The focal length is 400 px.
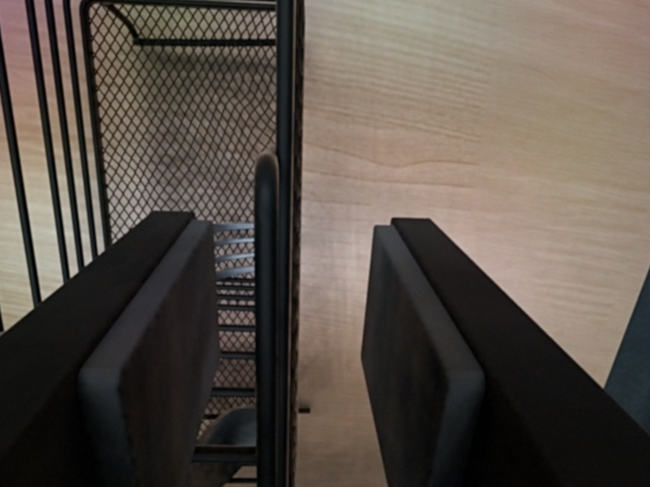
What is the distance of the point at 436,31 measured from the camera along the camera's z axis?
179mm

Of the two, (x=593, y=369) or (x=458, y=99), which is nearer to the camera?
(x=458, y=99)

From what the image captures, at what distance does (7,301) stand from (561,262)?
0.28 meters

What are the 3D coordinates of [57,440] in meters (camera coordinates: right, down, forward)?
(-0.019, 0.014, 0.028)

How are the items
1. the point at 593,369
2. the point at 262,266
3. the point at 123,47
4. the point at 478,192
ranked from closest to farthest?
1. the point at 262,266
2. the point at 123,47
3. the point at 478,192
4. the point at 593,369

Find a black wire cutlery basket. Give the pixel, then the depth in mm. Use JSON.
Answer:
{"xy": [277, 272], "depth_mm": 47}

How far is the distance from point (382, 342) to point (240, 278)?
11.9cm

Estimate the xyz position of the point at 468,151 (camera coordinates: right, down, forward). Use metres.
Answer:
(0.069, -0.044, 0.194)

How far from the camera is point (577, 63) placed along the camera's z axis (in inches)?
7.34

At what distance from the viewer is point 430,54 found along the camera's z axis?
18.2cm

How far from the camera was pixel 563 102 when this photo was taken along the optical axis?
0.19 m

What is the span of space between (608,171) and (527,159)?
0.138 feet

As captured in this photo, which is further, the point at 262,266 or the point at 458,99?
the point at 458,99

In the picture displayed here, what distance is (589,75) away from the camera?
188mm

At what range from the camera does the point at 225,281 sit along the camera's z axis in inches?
6.57

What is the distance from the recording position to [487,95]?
7.39 inches

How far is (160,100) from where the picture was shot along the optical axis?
179 millimetres

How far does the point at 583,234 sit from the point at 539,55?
0.09 meters
